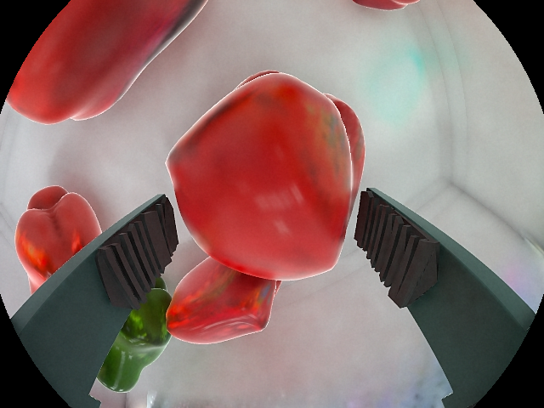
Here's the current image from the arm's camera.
Could you say whether pixel (138, 118) or pixel (223, 92) is closer to the end effector tips?
(A) pixel (138, 118)
(B) pixel (223, 92)
(B)
Before grasping pixel (326, 76), does the gripper need to go left?
(A) Yes
(B) No
(B)
Would pixel (326, 76) remain out ahead of the end effector after it moves 80 millimetres forward?
(A) No
(B) Yes
(A)
how far up or down should you move the gripper, in its own frame, to line up on pixel (326, 76)?
(A) 68 millimetres up
(B) 68 millimetres down
(A)
